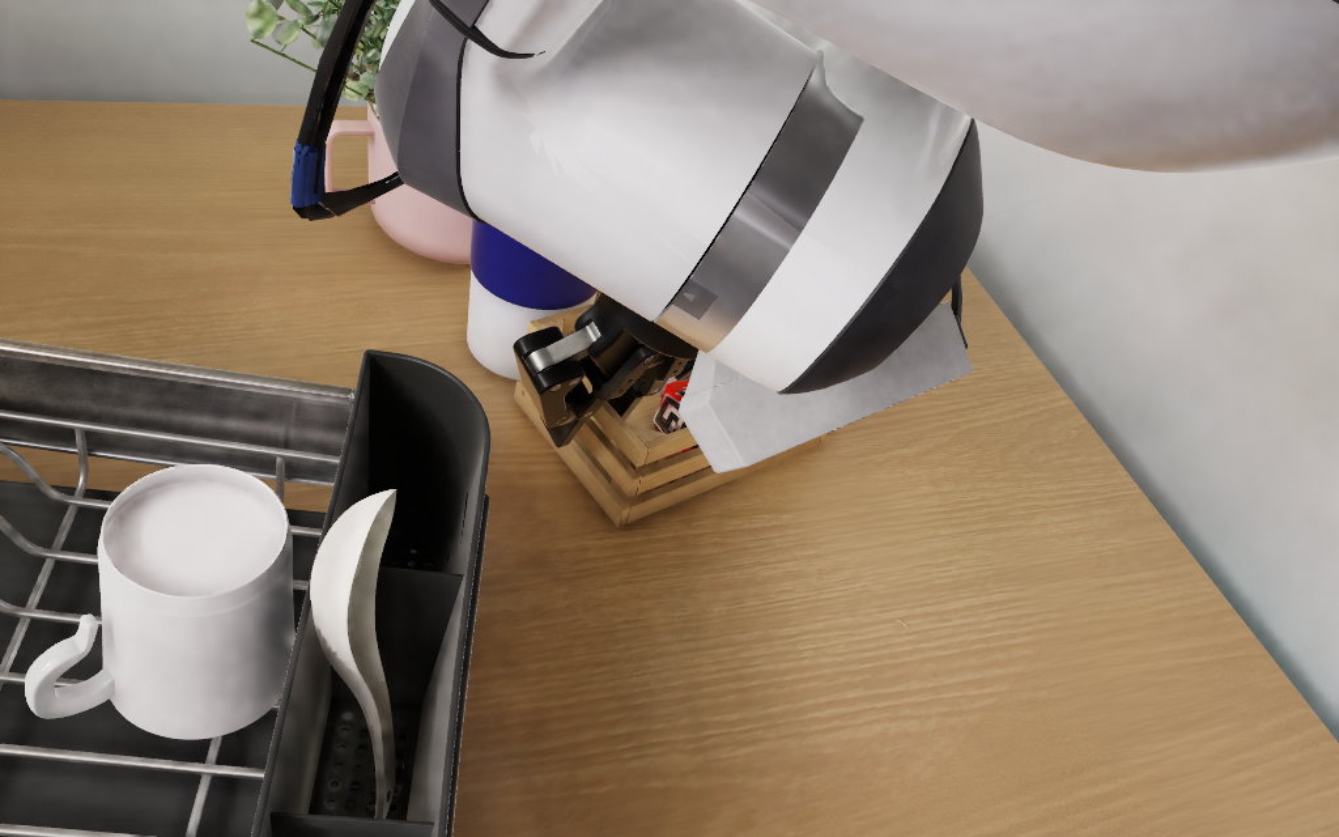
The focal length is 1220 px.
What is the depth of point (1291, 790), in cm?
63.4
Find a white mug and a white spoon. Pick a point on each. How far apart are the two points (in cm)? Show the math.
White mug: at (233, 569), depth ~ 43.6 cm
White spoon: at (345, 598), depth ~ 38.6 cm
Difference across the image ~ 5.4 cm
Depth difference = 43.6 - 38.6 = 5.0 cm
Distance = sqrt(difference across the image**2 + depth difference**2) = sqrt(5.4**2 + 5.0**2) = 7.4 cm
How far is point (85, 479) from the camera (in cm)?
53.9
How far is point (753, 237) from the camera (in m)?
0.334
